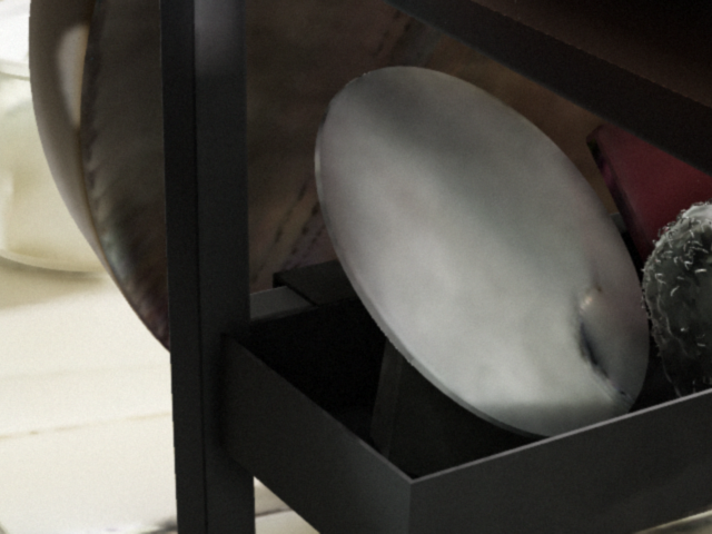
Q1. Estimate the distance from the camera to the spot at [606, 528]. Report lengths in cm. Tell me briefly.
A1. Roughly 60.1 cm.

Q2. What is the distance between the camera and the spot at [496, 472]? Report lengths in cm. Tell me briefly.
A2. 57.3 cm or so.

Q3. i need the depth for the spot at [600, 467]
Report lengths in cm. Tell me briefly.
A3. Approximately 59.2 cm.

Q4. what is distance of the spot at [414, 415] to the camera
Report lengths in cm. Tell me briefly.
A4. 62.5 cm from the camera.

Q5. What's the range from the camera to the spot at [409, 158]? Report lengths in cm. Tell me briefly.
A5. 63.0 cm from the camera.

